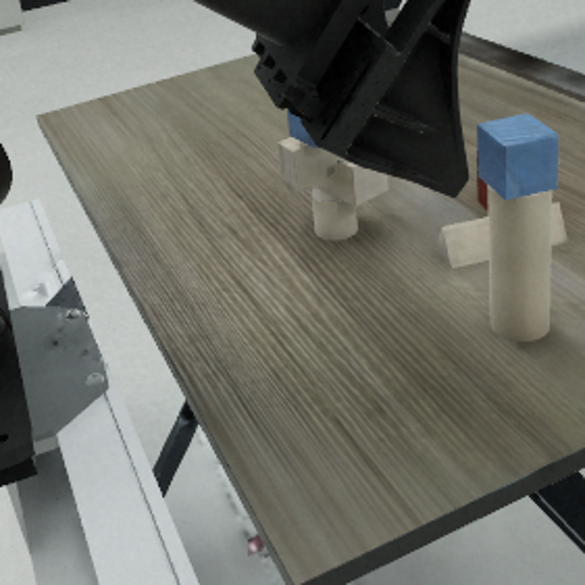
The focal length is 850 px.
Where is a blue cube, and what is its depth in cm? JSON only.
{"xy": [523, 138], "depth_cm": 40.0}
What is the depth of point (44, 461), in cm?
50.0
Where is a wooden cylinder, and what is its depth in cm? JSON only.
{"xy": [334, 215], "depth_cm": 56.4}
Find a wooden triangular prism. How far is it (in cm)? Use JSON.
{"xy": [475, 248], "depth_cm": 52.1}
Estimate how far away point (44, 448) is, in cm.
46.2
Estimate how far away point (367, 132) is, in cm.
36.6
